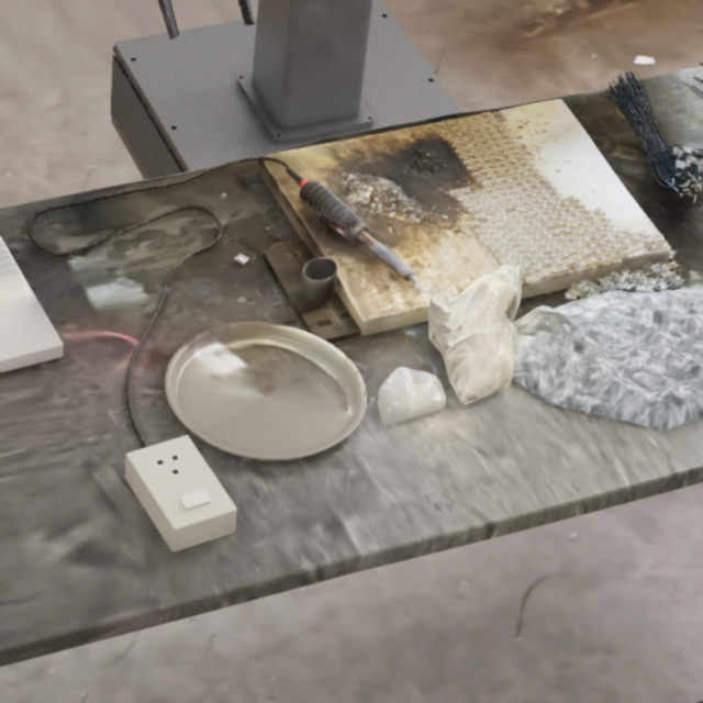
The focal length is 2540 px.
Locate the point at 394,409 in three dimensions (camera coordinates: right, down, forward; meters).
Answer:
(0.055, 0.074, 3.246)

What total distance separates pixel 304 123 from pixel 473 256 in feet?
2.981

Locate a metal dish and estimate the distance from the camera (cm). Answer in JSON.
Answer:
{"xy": [286, 397], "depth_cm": 327.1}

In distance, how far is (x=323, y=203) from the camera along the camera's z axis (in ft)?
11.439

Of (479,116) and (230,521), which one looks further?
(479,116)

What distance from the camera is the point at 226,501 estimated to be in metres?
3.074

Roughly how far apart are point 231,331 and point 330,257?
19.5 cm

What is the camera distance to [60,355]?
328.7 cm

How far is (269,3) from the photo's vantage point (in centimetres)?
422.8

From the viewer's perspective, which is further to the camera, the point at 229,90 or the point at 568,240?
the point at 229,90

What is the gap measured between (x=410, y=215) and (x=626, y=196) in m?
0.321

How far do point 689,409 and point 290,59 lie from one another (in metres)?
1.189

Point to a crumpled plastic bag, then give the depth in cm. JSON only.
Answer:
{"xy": [484, 367], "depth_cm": 329.9}

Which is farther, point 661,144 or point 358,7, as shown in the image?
point 358,7

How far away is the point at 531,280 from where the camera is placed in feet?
11.307

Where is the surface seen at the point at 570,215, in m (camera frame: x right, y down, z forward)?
(0.307, -0.190, 3.560)

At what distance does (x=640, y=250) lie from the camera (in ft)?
11.542

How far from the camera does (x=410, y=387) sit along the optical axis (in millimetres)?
3272

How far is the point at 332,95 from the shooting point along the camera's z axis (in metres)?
4.295
